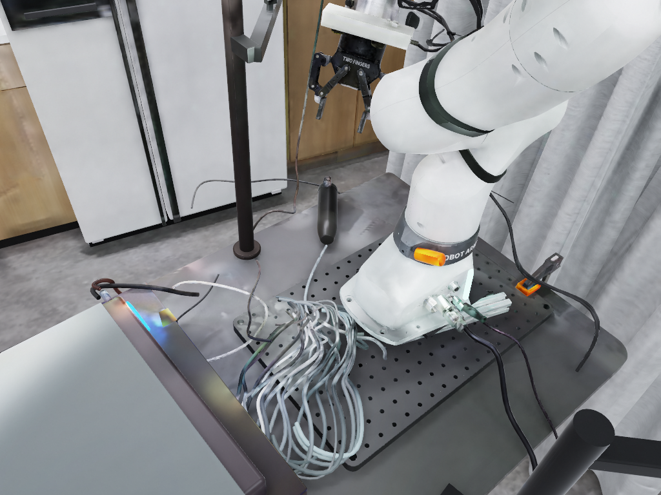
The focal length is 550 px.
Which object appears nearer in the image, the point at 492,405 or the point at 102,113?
the point at 492,405

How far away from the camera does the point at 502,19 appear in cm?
51.0

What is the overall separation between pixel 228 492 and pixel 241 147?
0.49 m

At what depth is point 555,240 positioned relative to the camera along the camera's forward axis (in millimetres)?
1240

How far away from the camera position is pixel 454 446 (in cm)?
75.8

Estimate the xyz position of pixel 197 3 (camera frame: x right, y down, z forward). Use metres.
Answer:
(-0.420, -0.773, 1.727)

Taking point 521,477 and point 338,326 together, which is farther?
point 521,477

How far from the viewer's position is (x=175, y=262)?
2.22 metres

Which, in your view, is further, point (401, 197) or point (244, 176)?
point (401, 197)

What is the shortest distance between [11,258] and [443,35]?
1902mm

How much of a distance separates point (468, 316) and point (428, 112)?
39.0 cm

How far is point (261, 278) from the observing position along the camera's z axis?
0.97 m

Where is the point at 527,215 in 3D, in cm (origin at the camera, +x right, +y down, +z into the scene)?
(47.1, -7.6, 130.4)

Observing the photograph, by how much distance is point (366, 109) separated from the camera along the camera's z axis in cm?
90.0

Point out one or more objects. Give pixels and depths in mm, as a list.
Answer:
- black cylinder [323,232]: 1011 mm

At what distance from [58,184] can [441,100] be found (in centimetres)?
188.2

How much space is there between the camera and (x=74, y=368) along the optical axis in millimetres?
667

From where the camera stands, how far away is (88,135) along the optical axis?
185.6 cm
